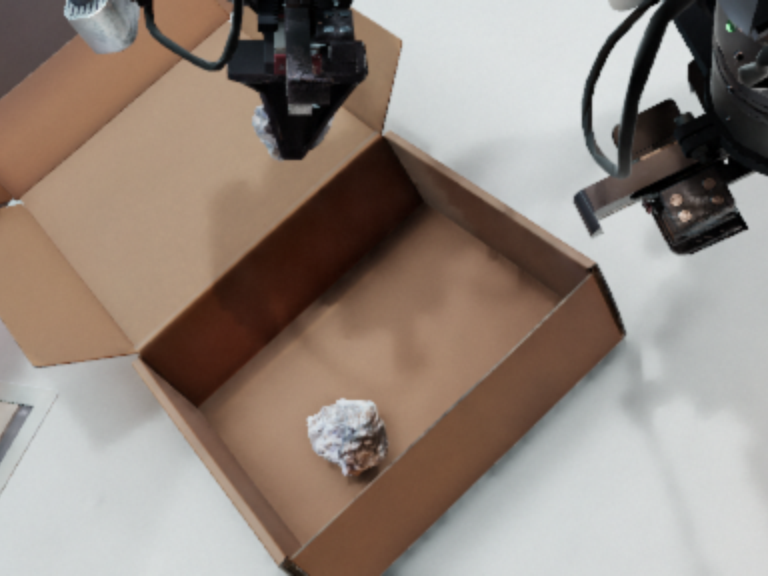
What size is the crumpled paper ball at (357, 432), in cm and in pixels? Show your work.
Physical size ≈ 3.9 cm
Edge pixels: (316, 453), (381, 420)
Apparent size = √((381 - 316)² + (453 - 420)²) = 73 px
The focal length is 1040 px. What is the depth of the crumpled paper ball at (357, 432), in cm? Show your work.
Distance = focal length × physical size / apparent size = 1040 × 3.9 / 73 = 55.6 cm
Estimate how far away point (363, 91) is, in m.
0.632
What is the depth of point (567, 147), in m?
0.640
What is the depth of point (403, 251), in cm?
64.1
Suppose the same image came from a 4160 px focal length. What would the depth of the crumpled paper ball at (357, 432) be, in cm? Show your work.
Distance = focal length × physical size / apparent size = 4160 × 3.9 / 73 = 222.2 cm
